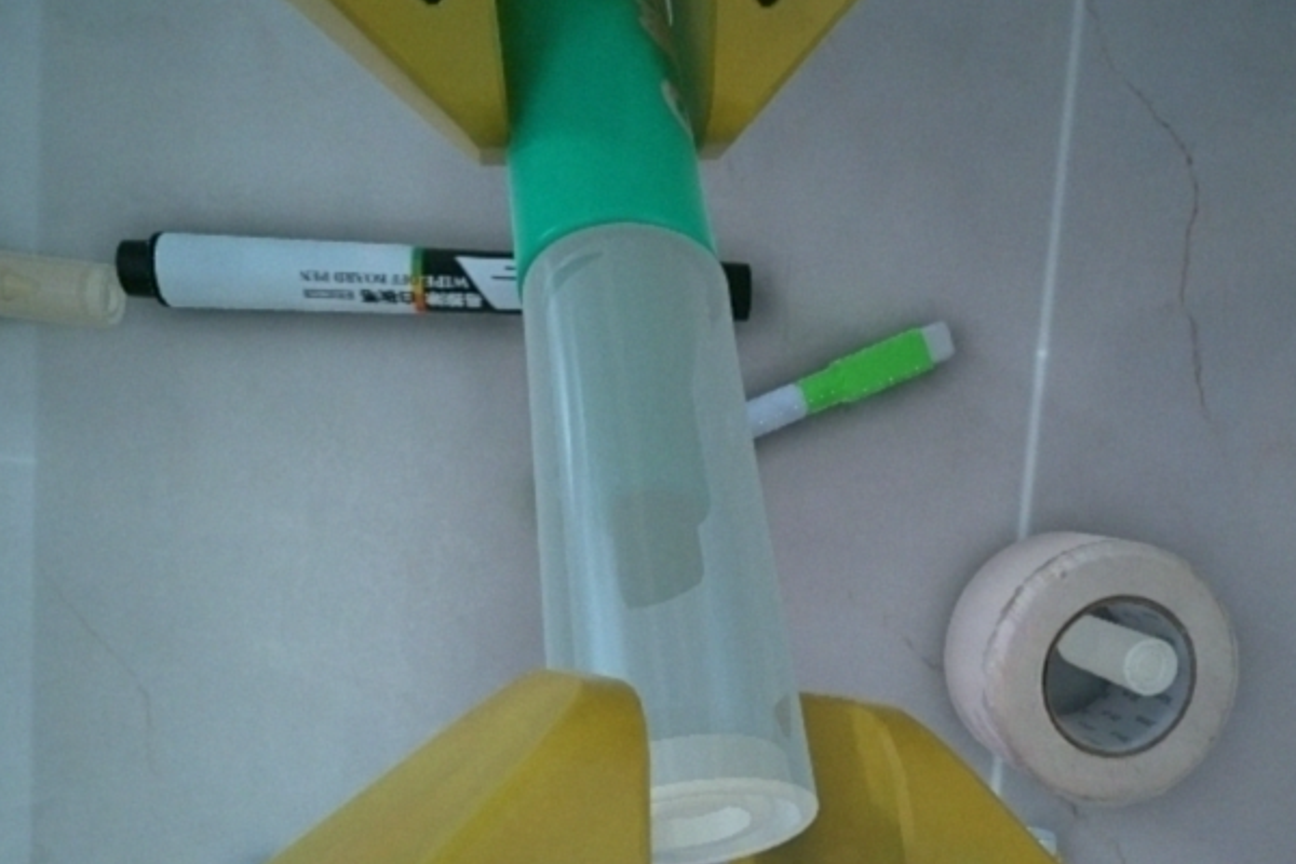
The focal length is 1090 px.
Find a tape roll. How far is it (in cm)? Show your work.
Position in the image: (1083, 752)
Endpoints: (977, 572), (1211, 748)
Apparent size = √((1211 − 977)² + (748 − 572)²) = 293 px
Real size ≈ 7.7 cm
Depth = focal length × real size / apparent size = 1090 × 7.7 / 293 = 28.6 cm
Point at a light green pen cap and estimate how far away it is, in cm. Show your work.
Position in the image: (886, 370)
Endpoints: (805, 397), (950, 337)
Apparent size = √((950 − 805)² + (397 − 337)²) = 157 px
Real size ≈ 4.2 cm
Depth = focal length × real size / apparent size = 1090 × 4.2 / 157 = 29.2 cm
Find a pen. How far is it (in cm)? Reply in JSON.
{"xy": [225, 286], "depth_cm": 25.3}
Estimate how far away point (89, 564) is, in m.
0.269
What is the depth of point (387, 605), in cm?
28.3
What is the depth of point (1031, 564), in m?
0.285
